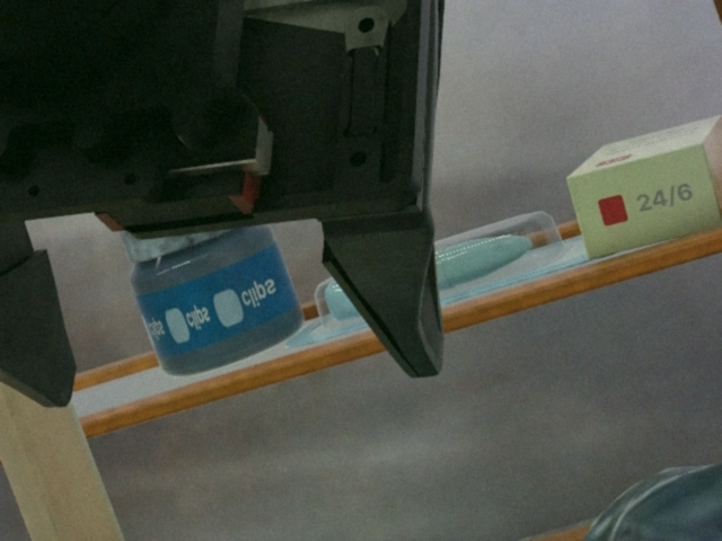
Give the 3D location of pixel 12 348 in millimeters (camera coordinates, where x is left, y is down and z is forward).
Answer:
(79, 18, 423)

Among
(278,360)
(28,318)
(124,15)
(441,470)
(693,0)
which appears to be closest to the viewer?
(124,15)

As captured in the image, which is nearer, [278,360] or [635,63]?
[278,360]

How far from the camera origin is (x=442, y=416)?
960 mm

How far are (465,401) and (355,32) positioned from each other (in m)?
0.62

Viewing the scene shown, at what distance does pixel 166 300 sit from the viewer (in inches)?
31.28

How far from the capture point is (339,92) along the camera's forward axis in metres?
0.35

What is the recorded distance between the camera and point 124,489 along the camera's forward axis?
99.3 cm

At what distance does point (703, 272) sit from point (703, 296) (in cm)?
1.3

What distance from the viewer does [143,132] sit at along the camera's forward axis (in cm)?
34.4

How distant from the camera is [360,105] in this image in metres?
0.34

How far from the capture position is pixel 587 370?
0.94 meters

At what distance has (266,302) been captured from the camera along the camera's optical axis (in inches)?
31.46

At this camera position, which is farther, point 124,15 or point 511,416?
point 511,416

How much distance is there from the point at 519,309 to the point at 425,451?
0.28 metres

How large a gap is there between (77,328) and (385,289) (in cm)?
63.5

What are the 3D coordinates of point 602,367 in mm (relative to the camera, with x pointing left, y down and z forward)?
(-123, 49, 943)
